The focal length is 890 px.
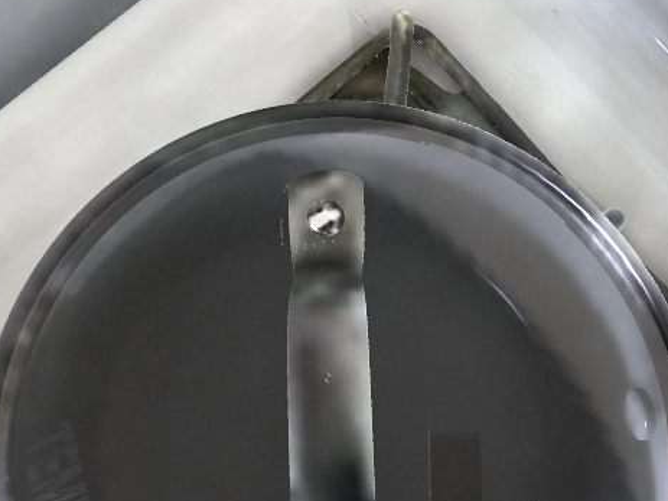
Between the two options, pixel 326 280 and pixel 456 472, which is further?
pixel 326 280

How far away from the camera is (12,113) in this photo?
0.34 m

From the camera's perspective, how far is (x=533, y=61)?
1.159 feet

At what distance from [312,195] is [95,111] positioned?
0.17 m

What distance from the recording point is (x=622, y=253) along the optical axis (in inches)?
8.13

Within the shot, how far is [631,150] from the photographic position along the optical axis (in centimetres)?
34.6

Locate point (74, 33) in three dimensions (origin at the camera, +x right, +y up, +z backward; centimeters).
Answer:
(-11.7, 9.8, -40.1)

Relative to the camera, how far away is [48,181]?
1.123 ft

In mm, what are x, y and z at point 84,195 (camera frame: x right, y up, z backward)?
(-98, 21, -347)

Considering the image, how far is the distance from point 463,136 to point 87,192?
18.5cm

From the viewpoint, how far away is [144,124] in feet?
1.15

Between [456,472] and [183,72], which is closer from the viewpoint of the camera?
[456,472]

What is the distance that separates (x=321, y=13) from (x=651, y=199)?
0.15 m

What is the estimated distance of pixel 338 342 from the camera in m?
0.17

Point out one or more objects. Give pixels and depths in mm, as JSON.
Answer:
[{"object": "grate", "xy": [398, 28], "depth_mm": 316}]

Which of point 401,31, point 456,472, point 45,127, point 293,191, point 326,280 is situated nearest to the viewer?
point 456,472

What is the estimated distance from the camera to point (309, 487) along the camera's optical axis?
160 mm

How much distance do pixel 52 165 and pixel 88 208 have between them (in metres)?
0.14
